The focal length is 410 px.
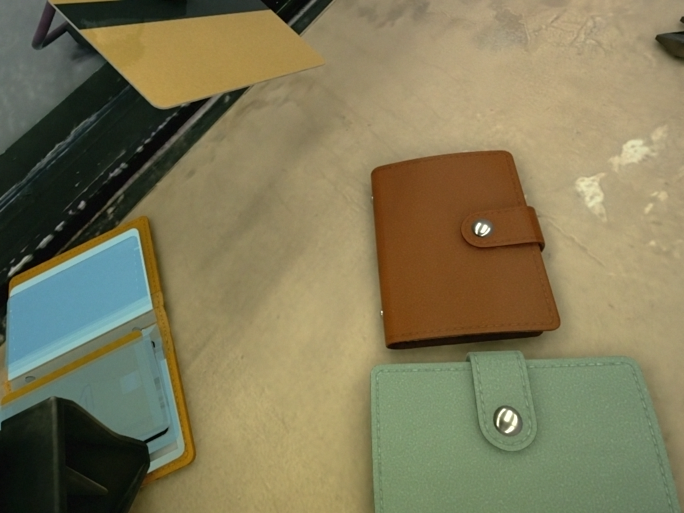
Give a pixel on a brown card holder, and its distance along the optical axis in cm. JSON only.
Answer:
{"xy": [441, 212], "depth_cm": 21.6}

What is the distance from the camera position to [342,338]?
216 millimetres

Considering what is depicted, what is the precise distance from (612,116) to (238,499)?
0.958 ft

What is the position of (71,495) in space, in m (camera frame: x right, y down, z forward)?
(-0.099, 0.088, 0.149)

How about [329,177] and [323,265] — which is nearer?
[323,265]

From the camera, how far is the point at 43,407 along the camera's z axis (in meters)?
0.137

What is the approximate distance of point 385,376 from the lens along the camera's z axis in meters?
0.175

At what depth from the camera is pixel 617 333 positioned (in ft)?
0.624

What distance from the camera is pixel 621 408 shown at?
15.2 centimetres

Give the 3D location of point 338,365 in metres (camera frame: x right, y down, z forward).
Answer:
(-0.002, 0.056, 0.210)

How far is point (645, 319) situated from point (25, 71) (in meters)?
0.521

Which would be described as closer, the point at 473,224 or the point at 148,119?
the point at 473,224

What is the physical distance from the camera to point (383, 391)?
171 millimetres

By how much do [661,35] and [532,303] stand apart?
0.205m

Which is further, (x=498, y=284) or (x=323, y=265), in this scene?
(x=323, y=265)

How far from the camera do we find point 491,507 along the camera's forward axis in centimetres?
15.0

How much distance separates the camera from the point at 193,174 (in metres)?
0.291

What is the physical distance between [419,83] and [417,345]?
184mm
